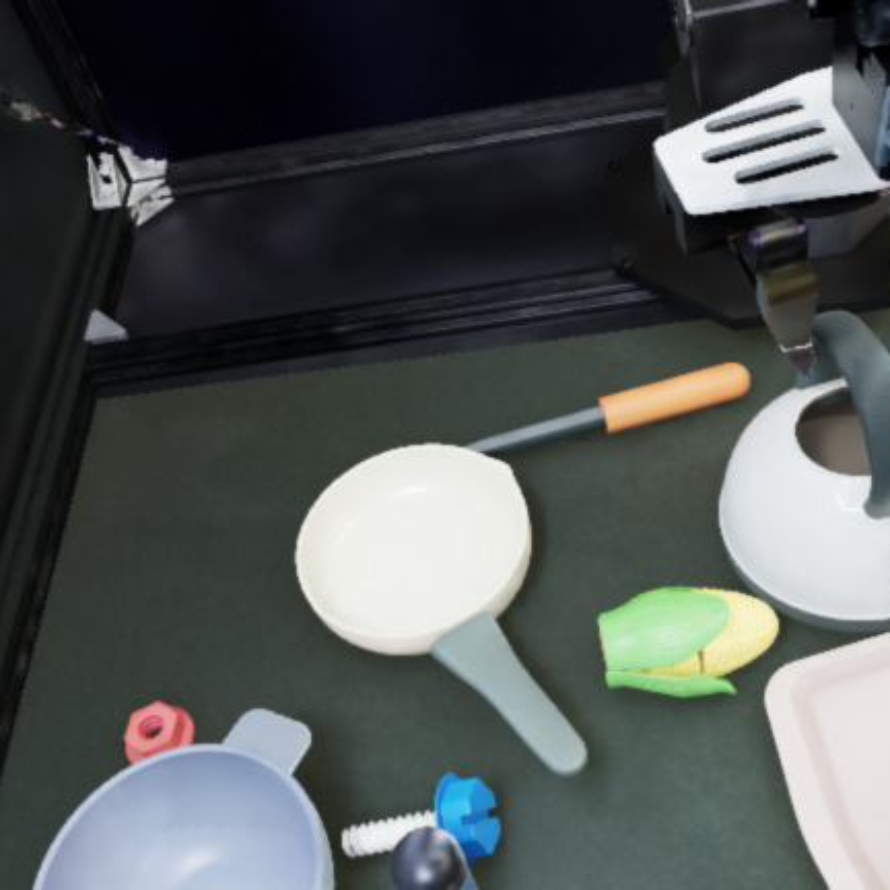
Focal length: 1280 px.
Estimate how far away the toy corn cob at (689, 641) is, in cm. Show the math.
True size: about 7.6 cm
Endpoints: (602, 641), (772, 641)
Size in the image = 772 - 602 = 170 px
Distance from the camera = focal length * true size / size in the image = 1280 * 7.6 / 170 = 57.2 cm
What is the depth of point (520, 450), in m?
0.68
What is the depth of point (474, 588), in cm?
63.2
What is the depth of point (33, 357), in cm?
75.7
